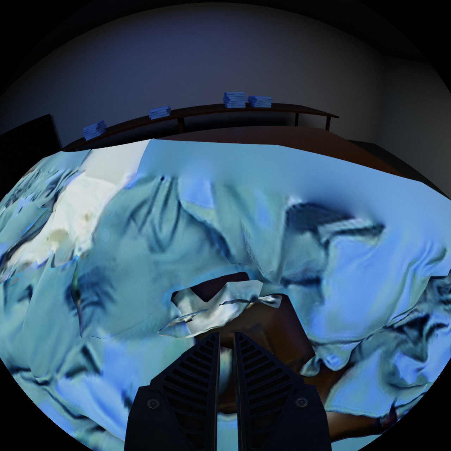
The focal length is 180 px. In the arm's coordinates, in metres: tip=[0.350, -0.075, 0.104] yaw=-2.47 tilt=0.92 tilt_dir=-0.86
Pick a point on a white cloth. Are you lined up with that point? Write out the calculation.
White cloth: pixel (196, 310)
Where the gripper would land, going straight down: (232, 363)
Gap right in the picture ≈ -0.048 m
Gap up in the picture ≈ 0.073 m
Picture right, in the arm's axes = (cos(yaw), sin(yaw)) = (cos(-2.47), sin(-2.47)) = (-0.783, -0.622)
Picture up, in the arm's axes = (-sin(yaw), cos(yaw)) = (0.622, -0.783)
Move = gap right × picture right + gap up × picture up = -0.048 × (-0.783, -0.622) + 0.073 × (0.622, -0.783) = (0.083, -0.027) m
New position = tip + move = (0.350, -0.075) + (0.083, -0.027) = (0.433, -0.102) m
Distance to move = √(0.083² + (-0.027)²) = 0.087 m
Lined up (within 0.02 m)? 0.087 ≥ 0.02, so no
